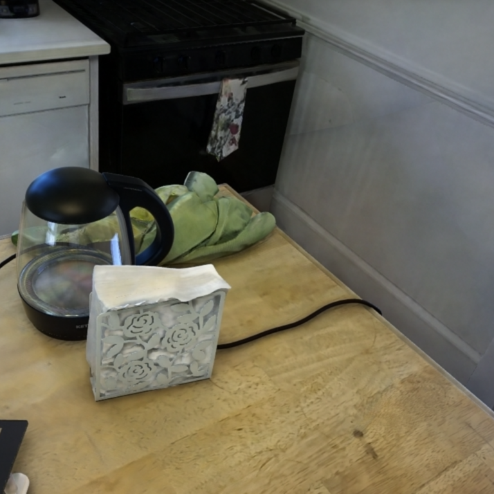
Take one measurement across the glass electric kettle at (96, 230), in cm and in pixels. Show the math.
True span ≈ 22.4 cm
Opposite edges: (84, 336), (103, 172)
Span in pixels = √((103 - 84)² + (336 - 172)²) = 165 px
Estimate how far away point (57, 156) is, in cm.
196.2
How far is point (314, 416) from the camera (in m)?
0.746
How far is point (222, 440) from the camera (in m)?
0.703
